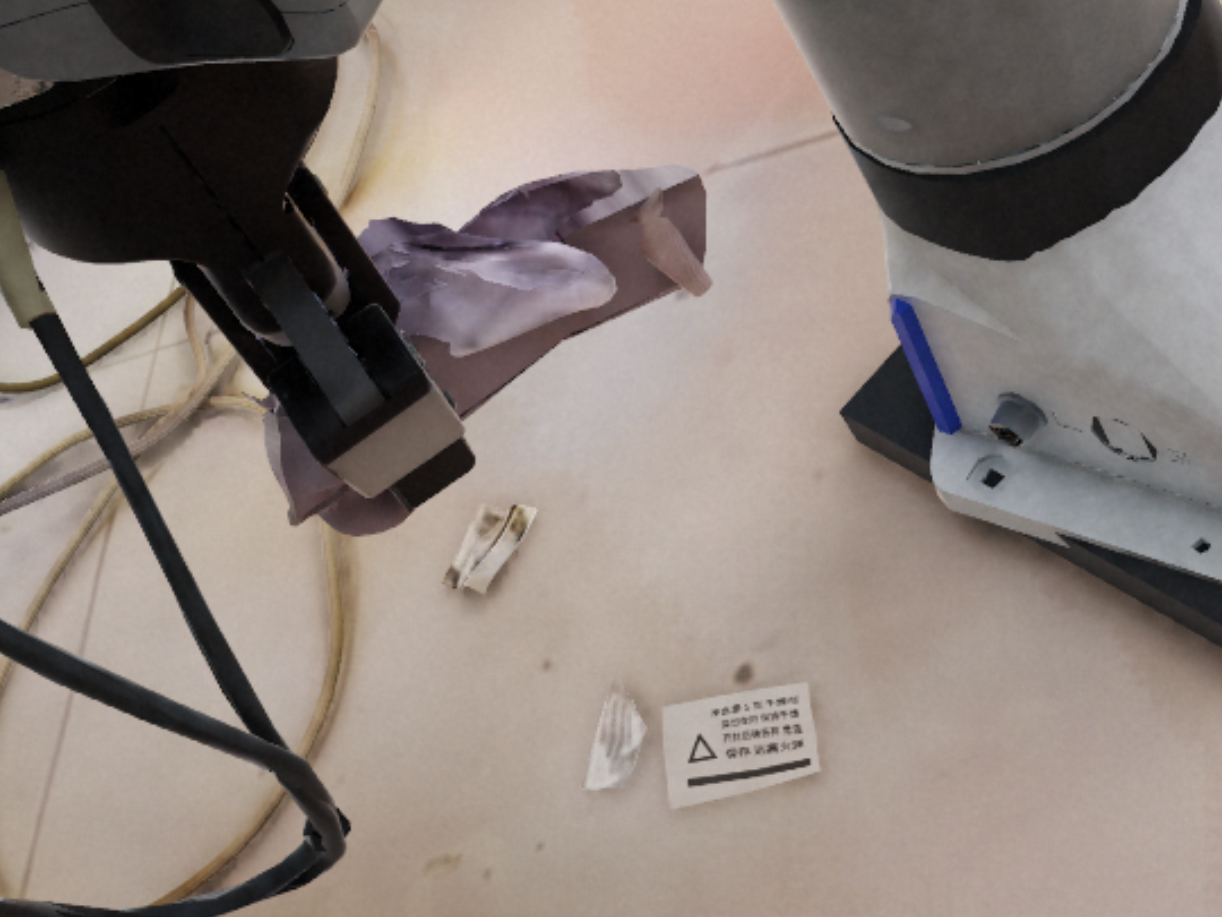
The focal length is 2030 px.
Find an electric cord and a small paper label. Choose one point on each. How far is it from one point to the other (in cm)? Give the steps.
Electric cord: pixel (331, 664), depth ≈ 80.9 cm
Small paper label: pixel (698, 732), depth ≈ 70.4 cm
Gap across the image ≈ 13.7 cm
Depth gap = 80.9 - 70.4 = 10.5 cm
Total distance = √(gap across the image² + depth gap²) = √(13.7² + 10.5²) = 17.3 cm
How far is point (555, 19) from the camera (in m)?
1.004
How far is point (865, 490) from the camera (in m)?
0.737
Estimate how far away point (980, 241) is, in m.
0.608
